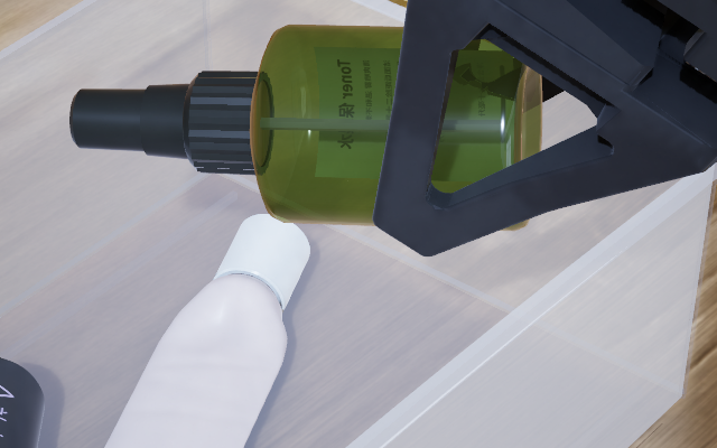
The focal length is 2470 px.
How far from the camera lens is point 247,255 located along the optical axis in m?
0.64

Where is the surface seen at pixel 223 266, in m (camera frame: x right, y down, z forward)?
(-0.035, 0.011, 0.636)

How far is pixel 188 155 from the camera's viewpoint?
52.3 cm

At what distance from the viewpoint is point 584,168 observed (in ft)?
1.55

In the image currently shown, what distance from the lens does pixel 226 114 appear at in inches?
20.36

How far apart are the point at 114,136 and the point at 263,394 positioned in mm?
106

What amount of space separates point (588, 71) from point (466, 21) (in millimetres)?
24

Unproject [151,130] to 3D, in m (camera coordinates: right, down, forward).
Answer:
(-0.044, -0.020, 0.524)

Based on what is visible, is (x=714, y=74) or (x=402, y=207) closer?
(x=714, y=74)

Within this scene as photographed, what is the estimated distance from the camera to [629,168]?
46.6 cm

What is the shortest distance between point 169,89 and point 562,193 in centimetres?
9.4

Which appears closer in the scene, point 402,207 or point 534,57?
point 534,57

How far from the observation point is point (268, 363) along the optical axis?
616 mm

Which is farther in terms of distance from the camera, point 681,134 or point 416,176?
point 416,176

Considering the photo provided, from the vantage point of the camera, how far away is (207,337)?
0.62 m

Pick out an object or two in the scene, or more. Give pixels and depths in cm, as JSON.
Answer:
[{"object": "cosmetic tube", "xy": [208, 342], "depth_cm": 62.2}]

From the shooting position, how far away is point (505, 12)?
1.466ft

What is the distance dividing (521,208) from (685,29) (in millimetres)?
53
